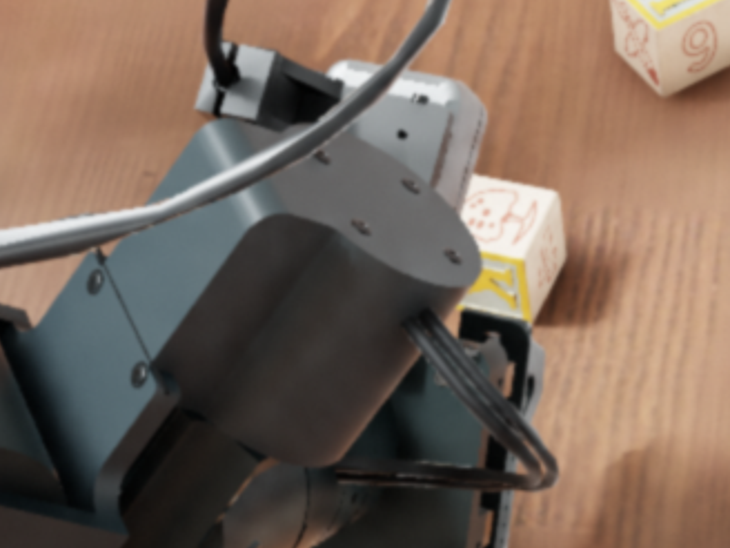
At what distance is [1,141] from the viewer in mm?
1139

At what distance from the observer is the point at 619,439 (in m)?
1.016

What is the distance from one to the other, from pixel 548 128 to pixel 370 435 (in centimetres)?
24.7

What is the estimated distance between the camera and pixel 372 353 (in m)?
0.792

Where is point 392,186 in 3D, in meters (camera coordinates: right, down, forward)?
(0.007, -0.021, 0.815)

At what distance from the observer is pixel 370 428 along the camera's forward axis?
887 millimetres

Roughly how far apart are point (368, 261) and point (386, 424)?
0.125 meters

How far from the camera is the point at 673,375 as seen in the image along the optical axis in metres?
1.031

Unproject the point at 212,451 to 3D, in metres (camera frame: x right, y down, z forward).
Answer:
(-0.035, 0.041, 0.802)

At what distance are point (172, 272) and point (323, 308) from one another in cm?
3.5

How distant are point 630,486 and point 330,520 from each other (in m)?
0.155

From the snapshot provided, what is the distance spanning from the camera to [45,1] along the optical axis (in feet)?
3.889

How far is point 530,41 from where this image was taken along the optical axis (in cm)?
114.0

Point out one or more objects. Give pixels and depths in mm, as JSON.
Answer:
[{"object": "yellow sided block", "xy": [684, 14], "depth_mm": 1096}]

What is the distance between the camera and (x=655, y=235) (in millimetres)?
1072
